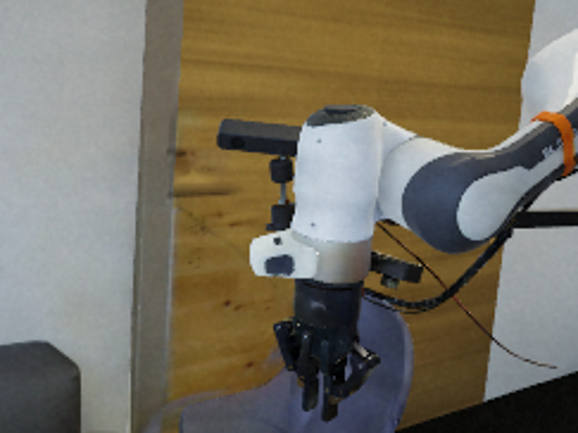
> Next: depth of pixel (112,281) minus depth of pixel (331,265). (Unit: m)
1.50 m
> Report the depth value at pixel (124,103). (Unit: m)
2.16 m
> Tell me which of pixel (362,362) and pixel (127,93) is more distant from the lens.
pixel (127,93)
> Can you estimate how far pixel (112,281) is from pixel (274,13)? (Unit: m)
1.08 m
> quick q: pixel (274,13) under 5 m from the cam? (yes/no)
yes
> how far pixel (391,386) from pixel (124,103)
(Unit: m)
1.19 m
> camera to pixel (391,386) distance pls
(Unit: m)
2.23 m
